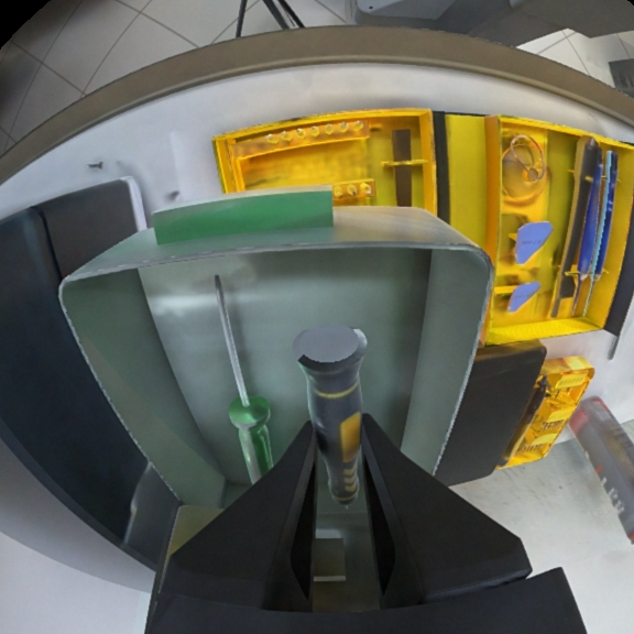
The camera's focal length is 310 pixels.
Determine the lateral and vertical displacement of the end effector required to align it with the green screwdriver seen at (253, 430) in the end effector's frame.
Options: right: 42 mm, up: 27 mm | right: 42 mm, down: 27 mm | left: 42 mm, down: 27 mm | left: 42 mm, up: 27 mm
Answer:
left: 42 mm, down: 27 mm
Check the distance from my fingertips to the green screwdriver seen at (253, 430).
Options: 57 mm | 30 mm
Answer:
57 mm
